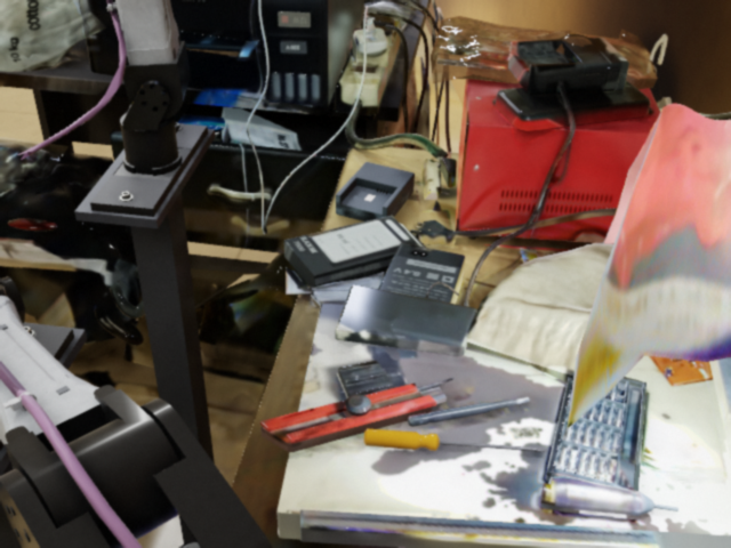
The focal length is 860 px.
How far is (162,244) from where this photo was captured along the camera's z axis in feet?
3.588

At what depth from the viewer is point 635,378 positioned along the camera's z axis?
2.413 feet

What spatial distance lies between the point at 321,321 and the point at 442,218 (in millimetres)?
282

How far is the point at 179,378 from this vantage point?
1.233 metres

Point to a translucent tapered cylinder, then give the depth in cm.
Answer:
[607,498], 61.3 cm

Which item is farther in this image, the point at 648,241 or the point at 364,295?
the point at 364,295

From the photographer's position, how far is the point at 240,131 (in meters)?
1.343

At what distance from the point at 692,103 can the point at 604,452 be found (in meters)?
0.872

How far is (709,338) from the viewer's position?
0.442 meters

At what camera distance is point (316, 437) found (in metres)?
0.659

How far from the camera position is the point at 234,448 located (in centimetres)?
170.5

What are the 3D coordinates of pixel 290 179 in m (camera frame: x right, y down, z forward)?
(-0.114, -0.143, 1.303)

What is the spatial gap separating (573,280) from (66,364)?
473 mm

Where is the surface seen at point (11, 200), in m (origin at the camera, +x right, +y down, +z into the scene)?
(-0.689, -0.144, 1.673)

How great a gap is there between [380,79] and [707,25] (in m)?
0.507

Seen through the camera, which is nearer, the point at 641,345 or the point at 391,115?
the point at 641,345

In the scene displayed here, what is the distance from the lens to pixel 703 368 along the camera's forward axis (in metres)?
0.743

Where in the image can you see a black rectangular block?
(351, 252)

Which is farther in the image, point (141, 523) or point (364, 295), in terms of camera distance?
point (364, 295)
